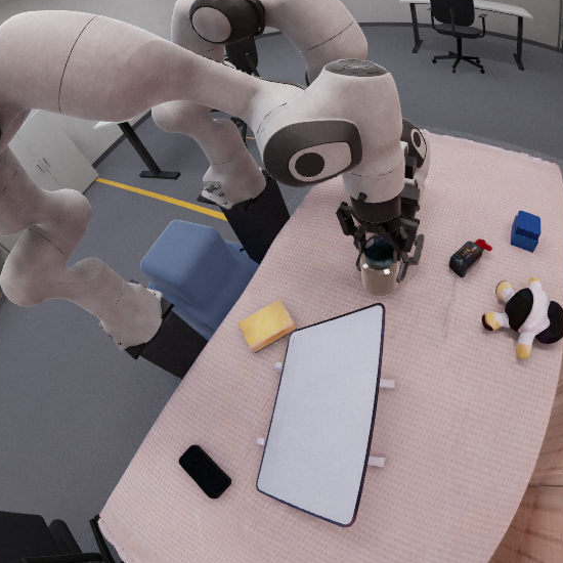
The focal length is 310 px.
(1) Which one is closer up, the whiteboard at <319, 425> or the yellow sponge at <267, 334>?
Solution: whiteboard
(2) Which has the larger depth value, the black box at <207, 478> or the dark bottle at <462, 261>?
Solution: dark bottle
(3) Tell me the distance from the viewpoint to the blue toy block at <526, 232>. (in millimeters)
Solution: 525
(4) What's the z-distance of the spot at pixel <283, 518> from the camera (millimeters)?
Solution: 425
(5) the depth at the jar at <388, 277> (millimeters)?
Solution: 550
